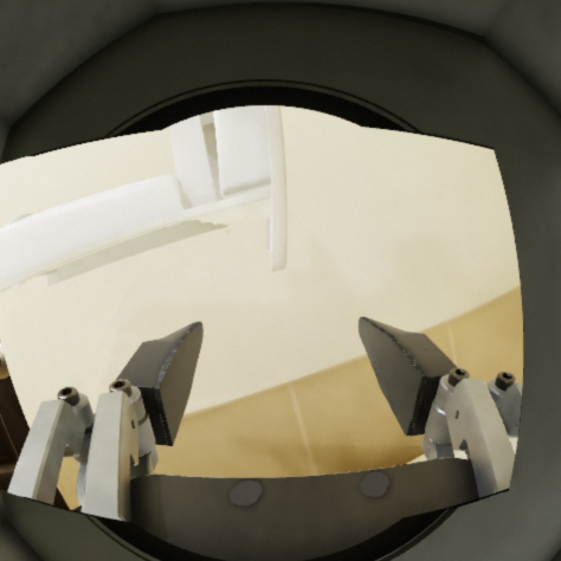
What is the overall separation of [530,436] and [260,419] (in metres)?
0.471

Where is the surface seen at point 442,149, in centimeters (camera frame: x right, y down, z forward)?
(31.0, -25.4, 53.8)

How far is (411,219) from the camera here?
0.510 meters

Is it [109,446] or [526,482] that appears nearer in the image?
[526,482]

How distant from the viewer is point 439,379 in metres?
0.074

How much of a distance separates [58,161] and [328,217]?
1.416ft

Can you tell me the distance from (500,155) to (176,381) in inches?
3.62

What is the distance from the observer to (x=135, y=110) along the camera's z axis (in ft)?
0.046

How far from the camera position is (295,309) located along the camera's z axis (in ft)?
1.509

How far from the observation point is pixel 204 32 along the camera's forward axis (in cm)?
1.5

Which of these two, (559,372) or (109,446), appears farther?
(109,446)

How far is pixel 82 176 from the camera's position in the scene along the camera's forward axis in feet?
1.340

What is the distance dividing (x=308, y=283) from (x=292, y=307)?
4.1 centimetres

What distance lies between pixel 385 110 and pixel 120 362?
46.9 centimetres

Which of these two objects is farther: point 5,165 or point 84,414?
point 5,165

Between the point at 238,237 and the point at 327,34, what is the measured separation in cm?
44.1

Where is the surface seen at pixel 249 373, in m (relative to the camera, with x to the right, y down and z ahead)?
(-0.044, 0.130, 0.441)

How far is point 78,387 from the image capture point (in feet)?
1.274

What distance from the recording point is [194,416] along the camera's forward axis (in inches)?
16.57

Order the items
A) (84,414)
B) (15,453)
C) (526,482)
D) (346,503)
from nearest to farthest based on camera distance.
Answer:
(526,482) → (346,503) → (84,414) → (15,453)

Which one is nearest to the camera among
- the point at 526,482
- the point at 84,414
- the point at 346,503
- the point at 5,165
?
the point at 526,482

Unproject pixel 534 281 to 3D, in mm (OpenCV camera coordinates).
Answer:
(13, 0, 13)

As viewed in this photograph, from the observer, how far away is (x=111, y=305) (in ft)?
1.339
